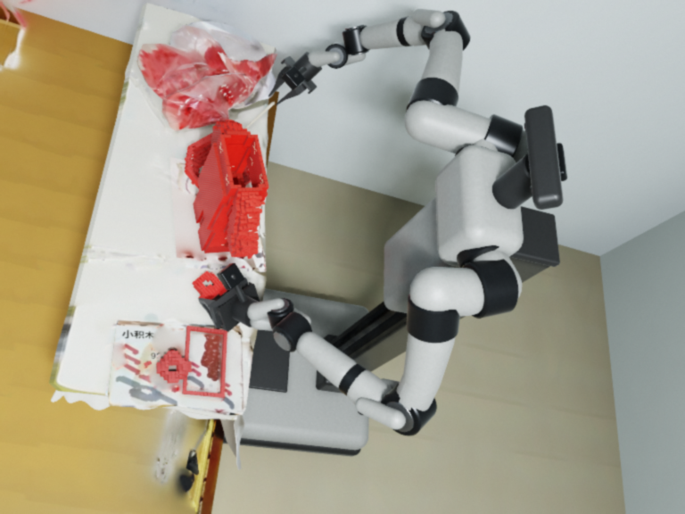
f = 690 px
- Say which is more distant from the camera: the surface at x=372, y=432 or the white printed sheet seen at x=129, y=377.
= surface at x=372, y=432
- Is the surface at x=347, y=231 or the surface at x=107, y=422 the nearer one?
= surface at x=107, y=422
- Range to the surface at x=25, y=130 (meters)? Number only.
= 1.87
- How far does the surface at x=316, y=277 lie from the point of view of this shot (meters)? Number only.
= 2.52
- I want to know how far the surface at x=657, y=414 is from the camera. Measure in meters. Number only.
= 2.60
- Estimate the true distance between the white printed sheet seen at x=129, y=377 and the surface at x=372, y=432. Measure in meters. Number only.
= 1.14
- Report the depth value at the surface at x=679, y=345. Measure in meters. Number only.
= 2.58
